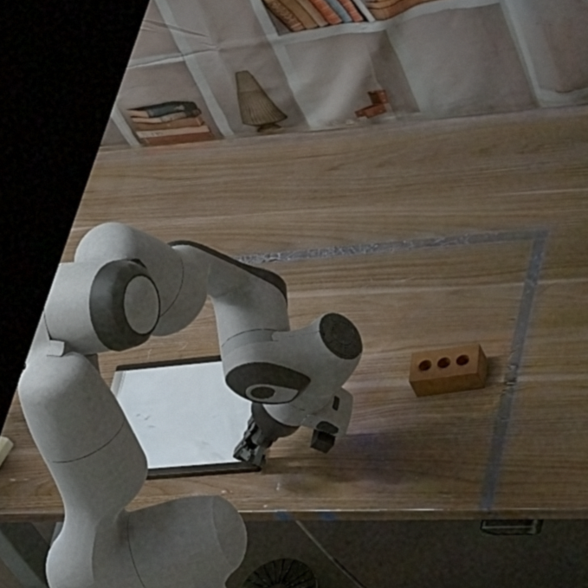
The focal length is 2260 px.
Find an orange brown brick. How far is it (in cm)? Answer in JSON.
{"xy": [423, 374], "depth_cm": 318.7}
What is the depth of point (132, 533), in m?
2.74
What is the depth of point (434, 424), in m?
3.17
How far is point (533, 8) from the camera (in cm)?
334.1
